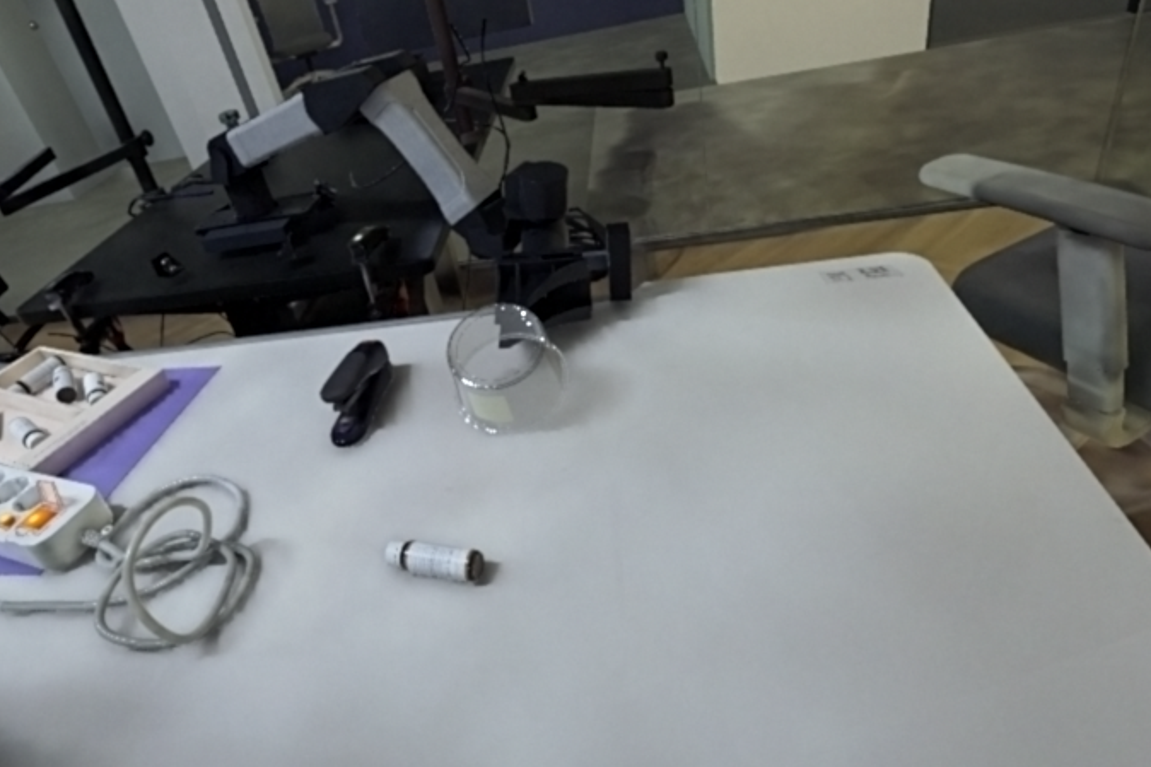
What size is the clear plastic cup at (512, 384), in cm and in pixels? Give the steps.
Actual size ≈ 12.7 cm
Endpoints: (475, 311), (534, 428)
Apparent size = √((534 - 475)² + (428 - 311)²) = 131 px
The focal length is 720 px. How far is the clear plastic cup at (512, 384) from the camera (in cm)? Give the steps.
Depth = focal length · actual size / apparent size = 720 · 12.7 / 131 = 69.8 cm
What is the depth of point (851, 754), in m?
0.399
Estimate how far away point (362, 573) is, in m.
0.585
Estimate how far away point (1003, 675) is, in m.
0.417
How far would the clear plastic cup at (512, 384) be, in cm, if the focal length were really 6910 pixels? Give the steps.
Depth = focal length · actual size / apparent size = 6910 · 12.7 / 131 = 669.9 cm
